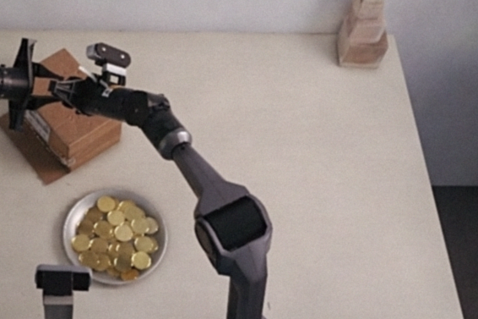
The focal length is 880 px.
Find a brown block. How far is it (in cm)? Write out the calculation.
Location: (360, 29)
Edge pixels: (343, 21), (383, 30)
Span in the image = √((383 - 343)² + (30 - 21)²) = 41 px
Real span ≈ 9.0 cm
Depth = focal length · real span / span in the image = 880 · 9.0 / 41 = 193.2 cm
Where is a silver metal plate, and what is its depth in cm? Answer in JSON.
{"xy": [149, 207], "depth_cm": 172.6}
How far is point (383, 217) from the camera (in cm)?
175.3
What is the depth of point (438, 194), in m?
2.639
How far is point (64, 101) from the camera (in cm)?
150.8
